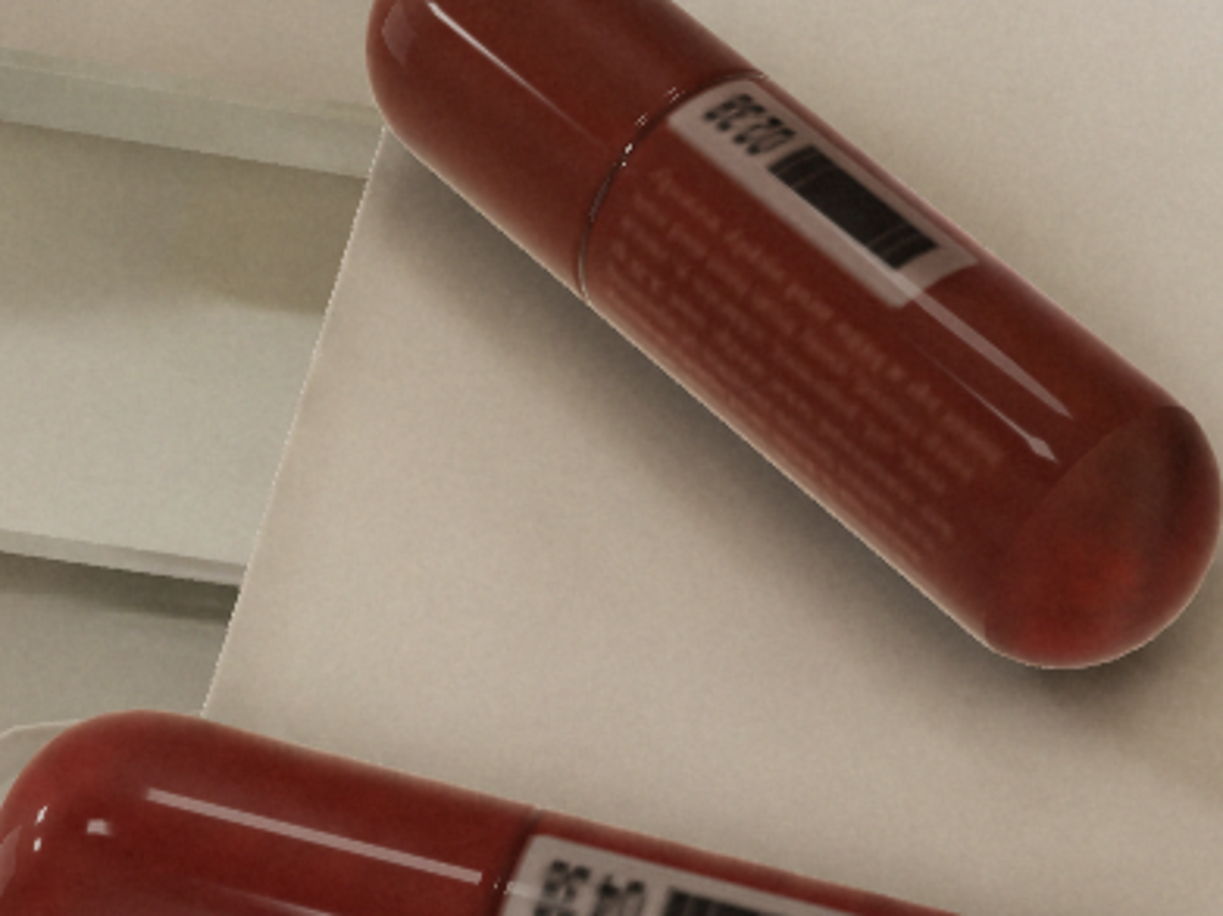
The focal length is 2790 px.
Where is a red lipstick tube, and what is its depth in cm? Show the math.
Position in the image: (627, 170)
Edge pixels: (694, 395), (888, 169)
Apparent size = √((888 − 694)² + (395 − 169)²) = 298 px
True size ≈ 2.1 cm
Distance from the camera = focal length × true size ÷ apparent size = 2790 × 2.1 ÷ 298 = 19.7 cm
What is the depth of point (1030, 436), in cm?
18.6
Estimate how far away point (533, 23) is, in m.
0.204
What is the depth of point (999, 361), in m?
0.189
